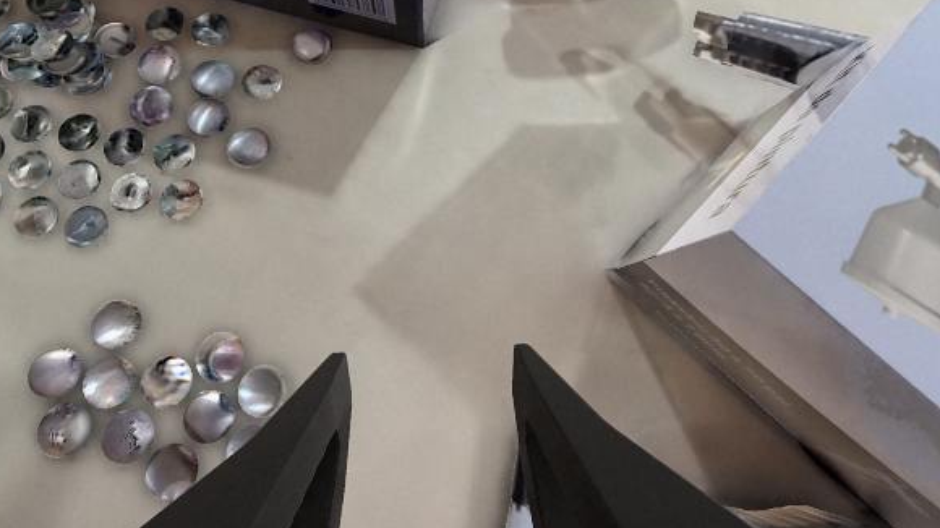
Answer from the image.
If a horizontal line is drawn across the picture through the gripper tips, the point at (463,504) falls below it.
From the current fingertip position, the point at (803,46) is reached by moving 16 cm to the right, 5 cm up and 13 cm forward.
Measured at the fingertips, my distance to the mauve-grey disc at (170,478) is 17 cm.
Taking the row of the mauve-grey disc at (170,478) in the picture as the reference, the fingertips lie above it.
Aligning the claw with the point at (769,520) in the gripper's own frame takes 12 cm to the right and 10 cm down.
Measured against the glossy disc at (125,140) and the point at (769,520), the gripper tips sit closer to the point at (769,520).
